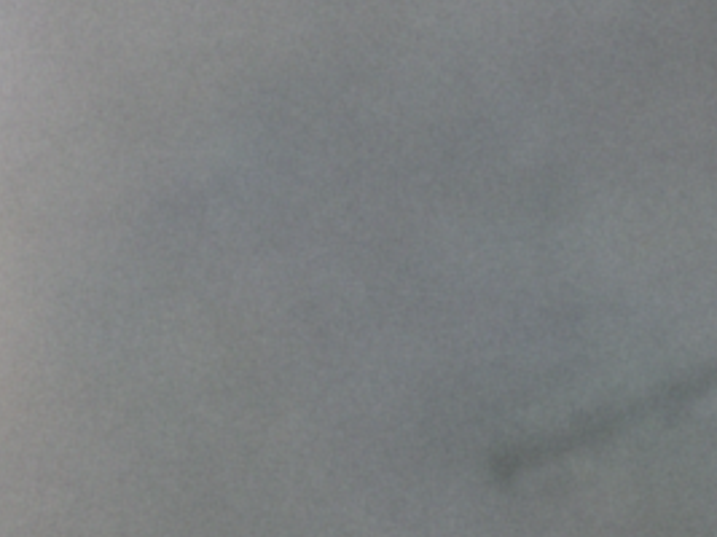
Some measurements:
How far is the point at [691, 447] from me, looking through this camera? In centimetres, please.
18.7 cm.
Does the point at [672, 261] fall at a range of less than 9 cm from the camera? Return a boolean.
false
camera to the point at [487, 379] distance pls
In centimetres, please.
18.6 cm.
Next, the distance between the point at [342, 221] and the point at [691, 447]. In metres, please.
Somewhere around 0.044 m.
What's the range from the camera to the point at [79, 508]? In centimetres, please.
19.7 cm.
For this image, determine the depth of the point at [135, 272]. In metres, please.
I'd say 0.185 m.
